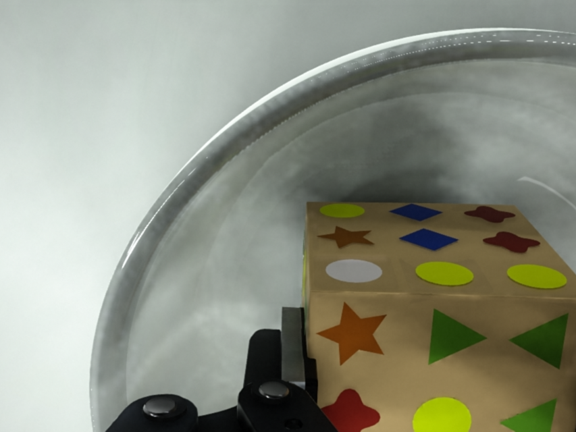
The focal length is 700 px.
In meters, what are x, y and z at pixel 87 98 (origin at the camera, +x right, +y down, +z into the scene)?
(-0.057, -0.033, 0.198)

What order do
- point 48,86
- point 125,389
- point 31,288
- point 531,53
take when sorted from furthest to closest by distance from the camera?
1. point 31,288
2. point 48,86
3. point 125,389
4. point 531,53

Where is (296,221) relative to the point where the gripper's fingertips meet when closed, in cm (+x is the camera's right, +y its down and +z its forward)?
(-2.8, -3.0, 3.1)

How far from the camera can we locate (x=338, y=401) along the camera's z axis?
0.136 metres

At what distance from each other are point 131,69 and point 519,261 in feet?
0.383

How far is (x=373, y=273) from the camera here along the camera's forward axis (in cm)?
13.6

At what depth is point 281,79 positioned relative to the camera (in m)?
0.197

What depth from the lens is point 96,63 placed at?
195 millimetres

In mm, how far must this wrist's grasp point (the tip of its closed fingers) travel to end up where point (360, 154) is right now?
54

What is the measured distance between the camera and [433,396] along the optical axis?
135mm

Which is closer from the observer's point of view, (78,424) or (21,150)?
(21,150)

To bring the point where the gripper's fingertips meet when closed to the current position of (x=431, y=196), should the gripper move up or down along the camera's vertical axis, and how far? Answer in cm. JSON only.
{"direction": "up", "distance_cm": 3.7}

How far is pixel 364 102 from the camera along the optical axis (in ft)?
0.558

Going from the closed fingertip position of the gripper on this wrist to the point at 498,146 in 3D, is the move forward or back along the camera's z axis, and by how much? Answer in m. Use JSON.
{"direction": "forward", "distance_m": 0.020}

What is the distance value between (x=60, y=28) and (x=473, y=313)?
13.5 centimetres

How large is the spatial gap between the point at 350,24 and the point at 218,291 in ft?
0.268

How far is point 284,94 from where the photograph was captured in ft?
0.385

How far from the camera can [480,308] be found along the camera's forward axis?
0.129 metres

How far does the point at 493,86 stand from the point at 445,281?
56mm

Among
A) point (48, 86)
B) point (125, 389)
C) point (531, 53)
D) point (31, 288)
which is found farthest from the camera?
point (31, 288)

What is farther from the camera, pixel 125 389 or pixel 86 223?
pixel 86 223

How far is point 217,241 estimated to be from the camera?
0.182 metres

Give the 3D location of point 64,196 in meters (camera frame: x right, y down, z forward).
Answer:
(-0.067, -0.006, 0.208)

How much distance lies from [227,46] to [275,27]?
0.014 metres

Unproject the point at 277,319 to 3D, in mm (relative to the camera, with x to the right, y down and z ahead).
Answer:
(-3, 31, 206)

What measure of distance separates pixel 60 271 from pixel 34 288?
1.1cm
